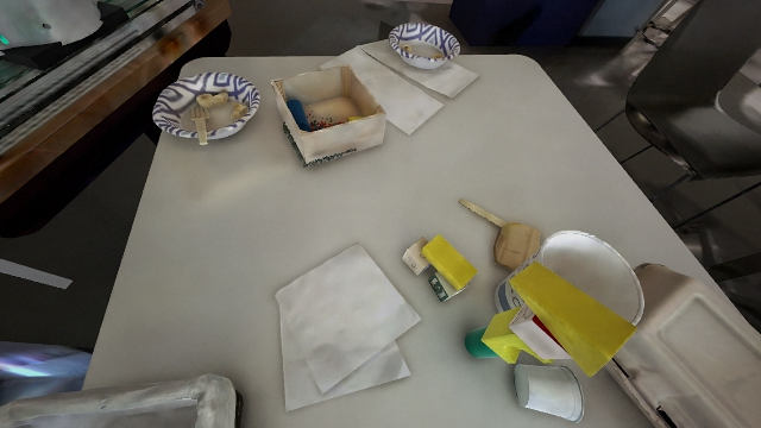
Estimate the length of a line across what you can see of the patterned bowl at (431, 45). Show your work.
Real size ≈ 15.0 cm
Edges: (391, 45), (460, 45)
Apparent size = 460 - 391 = 69 px
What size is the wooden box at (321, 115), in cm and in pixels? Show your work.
Real size ≈ 16.2 cm
Edges: (283, 125), (377, 101)
Apparent size = √((377 - 283)² + (125 - 101)²) = 97 px
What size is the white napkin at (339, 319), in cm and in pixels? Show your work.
Real size ≈ 14.2 cm
Edges: (323, 261), (360, 389)
Apparent size = √((360 - 323)² + (389 - 261)²) = 133 px
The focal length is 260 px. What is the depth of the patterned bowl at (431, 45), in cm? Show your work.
Depth = focal length · real size / apparent size = 260 · 15.0 / 69 = 56.5 cm
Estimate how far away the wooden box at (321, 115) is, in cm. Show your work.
Depth = focal length · real size / apparent size = 260 · 16.2 / 97 = 43.4 cm
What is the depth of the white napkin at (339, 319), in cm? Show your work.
Depth = focal length · real size / apparent size = 260 · 14.2 / 133 = 27.8 cm
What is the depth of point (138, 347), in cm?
26.4
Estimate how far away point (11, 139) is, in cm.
35.3
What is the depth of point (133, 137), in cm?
49.2
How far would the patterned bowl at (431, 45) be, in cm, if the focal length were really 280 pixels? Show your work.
Depth = focal length · real size / apparent size = 280 · 15.0 / 69 = 60.9 cm
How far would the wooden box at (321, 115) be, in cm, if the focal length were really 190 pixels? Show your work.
Depth = focal length · real size / apparent size = 190 · 16.2 / 97 = 31.7 cm
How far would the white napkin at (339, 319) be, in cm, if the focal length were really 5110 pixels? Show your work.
Depth = focal length · real size / apparent size = 5110 · 14.2 / 133 = 545.6 cm
